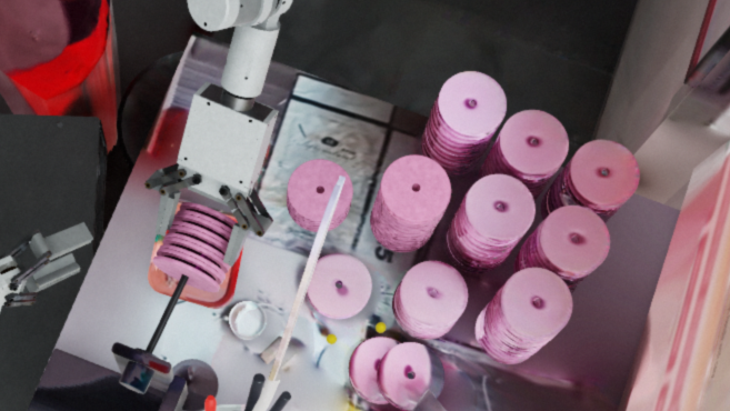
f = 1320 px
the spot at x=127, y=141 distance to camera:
2.14 m
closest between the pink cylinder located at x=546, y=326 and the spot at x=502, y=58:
the pink cylinder located at x=546, y=326
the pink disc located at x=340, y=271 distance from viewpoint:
1.77 m
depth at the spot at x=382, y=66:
2.53 m
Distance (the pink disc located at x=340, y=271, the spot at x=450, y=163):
0.21 m
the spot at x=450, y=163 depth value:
1.80 m
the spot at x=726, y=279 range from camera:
1.56 m
